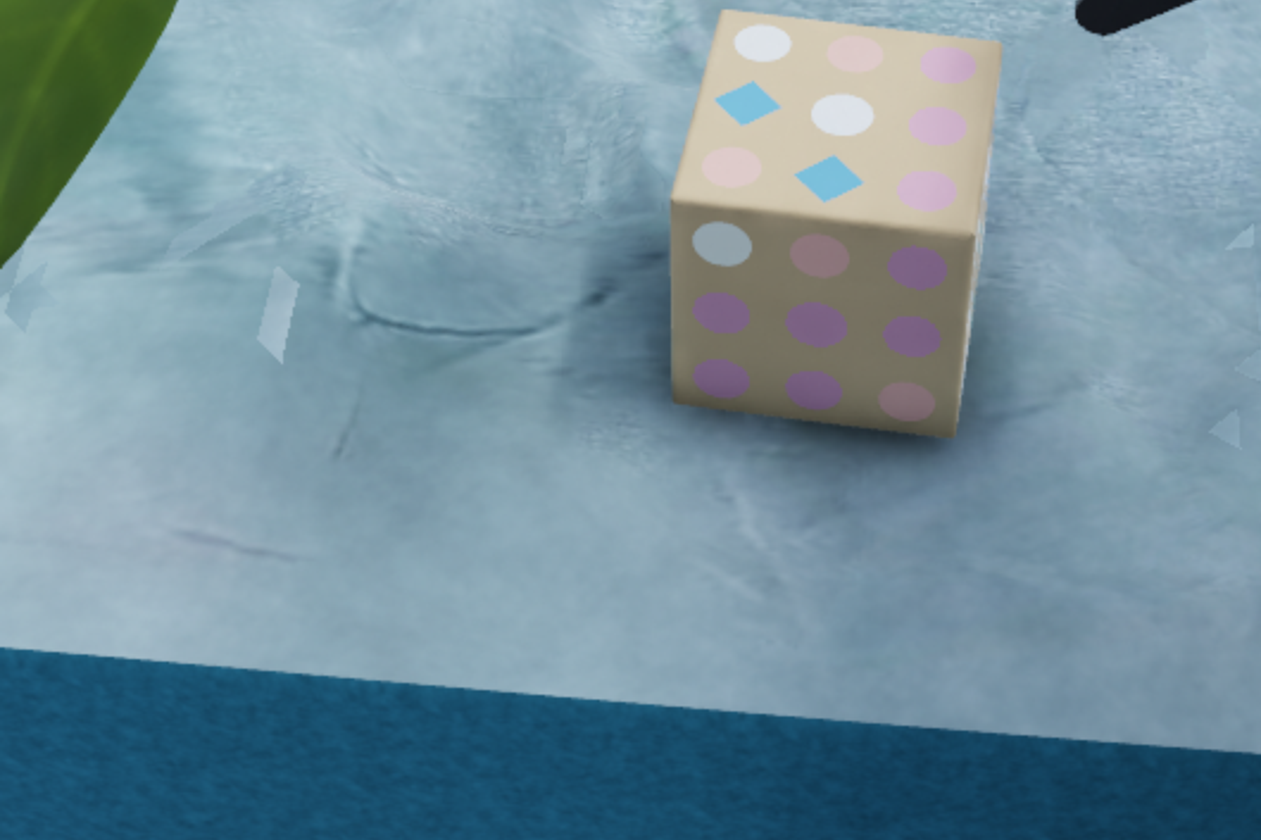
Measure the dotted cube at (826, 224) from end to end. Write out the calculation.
Actual size: about 7.8 cm
Edges: (803, 421), (850, 23)
Apparent size = sqrt((850 - 803)^2 + (421 - 23)^2) = 401 px
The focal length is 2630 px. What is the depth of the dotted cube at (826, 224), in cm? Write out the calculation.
Depth = focal length * actual size / apparent size = 2630 * 7.8 / 401 = 51.2 cm
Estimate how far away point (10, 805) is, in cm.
49.7
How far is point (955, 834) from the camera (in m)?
0.487
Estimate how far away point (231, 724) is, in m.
0.475
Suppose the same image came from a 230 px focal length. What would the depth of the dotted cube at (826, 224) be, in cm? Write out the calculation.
Depth = focal length * actual size / apparent size = 230 * 7.8 / 401 = 4.5 cm
